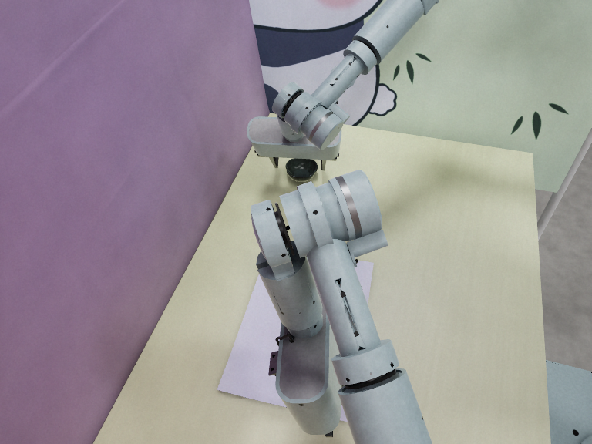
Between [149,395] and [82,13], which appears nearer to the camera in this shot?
[82,13]

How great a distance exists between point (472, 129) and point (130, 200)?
0.74 metres

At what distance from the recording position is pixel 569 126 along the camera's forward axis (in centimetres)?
100.4

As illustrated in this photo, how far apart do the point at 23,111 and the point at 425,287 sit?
2.106 feet

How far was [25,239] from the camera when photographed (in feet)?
1.63

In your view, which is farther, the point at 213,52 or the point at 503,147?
the point at 503,147

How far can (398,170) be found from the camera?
1036mm

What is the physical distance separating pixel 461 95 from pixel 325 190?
0.76 metres

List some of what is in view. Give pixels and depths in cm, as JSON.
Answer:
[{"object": "dark scalloped container", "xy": [300, 170], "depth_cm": 103.0}]

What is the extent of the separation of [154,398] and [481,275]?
0.57 m

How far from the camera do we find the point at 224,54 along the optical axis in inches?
35.86

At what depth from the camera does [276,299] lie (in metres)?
0.42

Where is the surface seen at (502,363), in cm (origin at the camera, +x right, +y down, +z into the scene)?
(31.1, 21.3, 74.2)

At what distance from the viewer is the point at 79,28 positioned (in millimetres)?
533

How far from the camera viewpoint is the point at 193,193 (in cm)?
85.5

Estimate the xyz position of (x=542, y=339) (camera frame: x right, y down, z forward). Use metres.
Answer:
(0.384, 0.183, 0.768)

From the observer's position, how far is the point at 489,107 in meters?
1.02

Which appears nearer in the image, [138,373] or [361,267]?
[138,373]
